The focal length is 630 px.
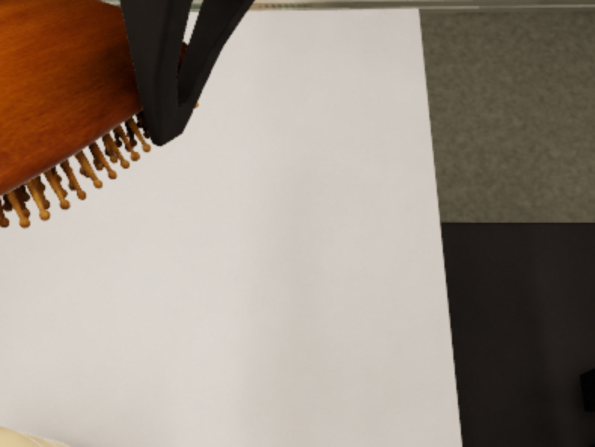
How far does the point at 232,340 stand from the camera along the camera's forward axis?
1.352 feet

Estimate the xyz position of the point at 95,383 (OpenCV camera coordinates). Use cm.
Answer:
(-13.0, 10.3, 40.1)

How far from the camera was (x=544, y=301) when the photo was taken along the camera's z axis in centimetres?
90.2

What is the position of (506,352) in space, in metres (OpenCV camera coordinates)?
(0.292, 0.182, 0.872)

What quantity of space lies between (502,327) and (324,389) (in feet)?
1.839

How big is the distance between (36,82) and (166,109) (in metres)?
0.039

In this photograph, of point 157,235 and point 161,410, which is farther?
point 157,235

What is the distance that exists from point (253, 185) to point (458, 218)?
0.845 meters

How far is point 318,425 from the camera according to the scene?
1.277 ft

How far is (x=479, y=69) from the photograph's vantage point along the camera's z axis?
1.375m

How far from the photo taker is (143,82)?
7.57 inches

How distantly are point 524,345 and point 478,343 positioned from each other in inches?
2.56

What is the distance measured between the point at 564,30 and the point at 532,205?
43.6 cm

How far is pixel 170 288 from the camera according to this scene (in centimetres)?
42.8

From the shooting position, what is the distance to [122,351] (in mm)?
410

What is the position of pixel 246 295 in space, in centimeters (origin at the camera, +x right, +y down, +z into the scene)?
(-3.5, 5.0, 42.5)

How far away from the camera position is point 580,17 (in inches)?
56.36

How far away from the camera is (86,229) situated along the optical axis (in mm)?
446

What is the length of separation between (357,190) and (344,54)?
0.118m
